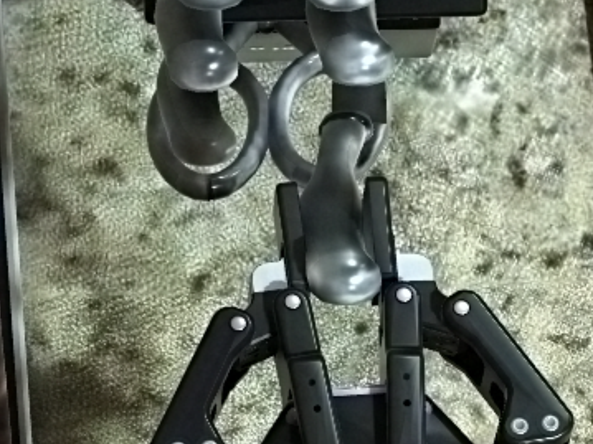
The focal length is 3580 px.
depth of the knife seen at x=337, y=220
Around 3.8 ft
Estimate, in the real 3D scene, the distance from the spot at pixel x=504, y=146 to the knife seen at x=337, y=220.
Around 1.1 ft
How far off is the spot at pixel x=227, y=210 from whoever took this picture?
Around 4.8 ft
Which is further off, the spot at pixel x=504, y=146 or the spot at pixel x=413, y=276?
The spot at pixel x=504, y=146
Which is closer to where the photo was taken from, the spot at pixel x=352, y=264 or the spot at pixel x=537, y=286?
The spot at pixel x=352, y=264
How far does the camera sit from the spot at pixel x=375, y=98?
Around 4.1 ft
